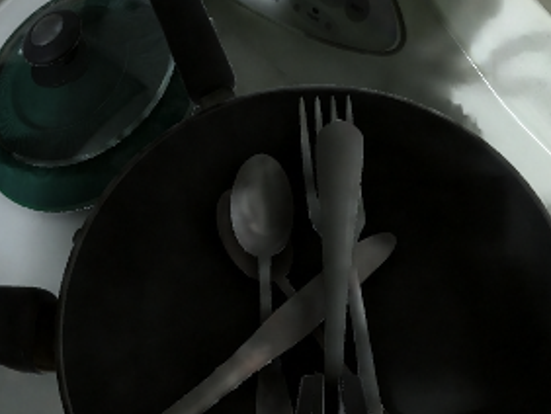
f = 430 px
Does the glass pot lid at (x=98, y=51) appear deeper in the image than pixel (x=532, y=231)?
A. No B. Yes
B.

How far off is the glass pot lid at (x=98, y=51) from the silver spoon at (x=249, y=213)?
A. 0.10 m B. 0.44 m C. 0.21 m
C.

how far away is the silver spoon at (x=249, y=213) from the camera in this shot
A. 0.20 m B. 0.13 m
A.

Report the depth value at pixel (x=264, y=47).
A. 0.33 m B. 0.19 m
A.

